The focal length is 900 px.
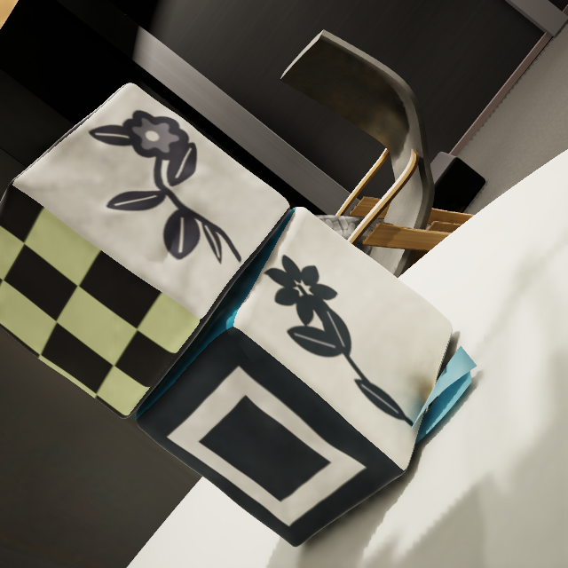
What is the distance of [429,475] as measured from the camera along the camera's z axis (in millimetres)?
280

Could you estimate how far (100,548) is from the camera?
181.9 centimetres

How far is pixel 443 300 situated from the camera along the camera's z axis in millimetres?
402

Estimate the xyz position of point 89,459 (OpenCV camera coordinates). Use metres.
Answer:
(-0.455, 0.410, 2.094)

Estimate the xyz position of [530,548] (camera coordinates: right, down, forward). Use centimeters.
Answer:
(5.5, 5.9, 20.0)

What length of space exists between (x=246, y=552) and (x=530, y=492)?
0.729 feet

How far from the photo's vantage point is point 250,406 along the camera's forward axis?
302 mm

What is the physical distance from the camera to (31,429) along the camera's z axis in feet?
6.662

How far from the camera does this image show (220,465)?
1.082 ft

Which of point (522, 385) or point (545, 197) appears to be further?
point (545, 197)

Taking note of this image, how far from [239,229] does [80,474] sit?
180.7 centimetres

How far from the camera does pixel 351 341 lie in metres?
0.309

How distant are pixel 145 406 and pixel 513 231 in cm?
16.9

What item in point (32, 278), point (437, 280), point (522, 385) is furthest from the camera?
point (437, 280)

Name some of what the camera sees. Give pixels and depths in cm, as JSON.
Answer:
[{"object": "patterned cube", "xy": [331, 399], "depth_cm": 29.1}]

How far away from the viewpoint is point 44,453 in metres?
1.985

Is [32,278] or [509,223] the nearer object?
[32,278]

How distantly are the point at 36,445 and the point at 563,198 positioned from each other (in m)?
1.813
